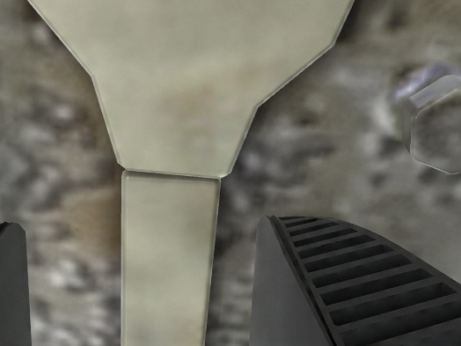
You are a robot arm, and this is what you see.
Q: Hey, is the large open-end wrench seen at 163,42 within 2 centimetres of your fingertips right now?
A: No
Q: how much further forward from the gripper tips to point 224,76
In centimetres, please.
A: 1.3
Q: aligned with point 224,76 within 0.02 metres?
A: No
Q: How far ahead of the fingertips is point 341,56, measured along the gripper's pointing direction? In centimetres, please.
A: 2.1
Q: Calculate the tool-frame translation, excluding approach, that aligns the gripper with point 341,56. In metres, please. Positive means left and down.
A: -0.035, -0.031
